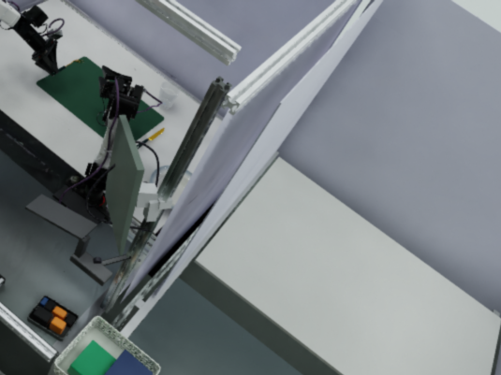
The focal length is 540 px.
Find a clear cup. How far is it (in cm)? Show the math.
Position in the image: (166, 93)
Edges: (161, 107), (173, 82)
Apparent size = sqrt((173 - 161)^2 + (107 - 82)^2) = 28 px
Physical size ≈ 11.6 cm
Distance from the camera = focal length * physical size / apparent size = 540 * 11.6 / 28 = 223.7 cm
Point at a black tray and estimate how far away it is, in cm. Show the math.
Position in the image: (36, 315)
Edges: (34, 306), (71, 329)
Apparent size = sqrt((71 - 34)^2 + (329 - 306)^2) = 44 px
Physical size ≈ 12.5 cm
Distance from the camera = focal length * physical size / apparent size = 540 * 12.5 / 44 = 153.4 cm
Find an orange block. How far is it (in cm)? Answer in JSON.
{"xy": [58, 320], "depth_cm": 155.0}
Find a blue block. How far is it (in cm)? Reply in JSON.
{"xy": [122, 373], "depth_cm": 149.3}
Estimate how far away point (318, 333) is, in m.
1.861
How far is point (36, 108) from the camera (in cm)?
206.0
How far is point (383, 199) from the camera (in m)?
2.227
